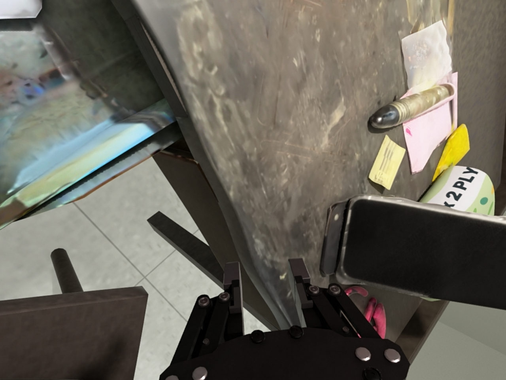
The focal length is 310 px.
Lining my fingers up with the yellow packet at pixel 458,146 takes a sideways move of 0.277 m to the right.
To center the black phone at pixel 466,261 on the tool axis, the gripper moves 0.180 m to the right and 0.047 m down.
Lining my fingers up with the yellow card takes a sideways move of 0.132 m to the right.
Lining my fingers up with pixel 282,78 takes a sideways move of 0.019 m to the right.
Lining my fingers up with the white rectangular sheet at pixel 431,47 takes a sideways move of 0.183 m to the right.
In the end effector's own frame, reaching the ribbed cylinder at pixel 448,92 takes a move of 0.218 m to the right, 0.074 m up and 0.188 m forward.
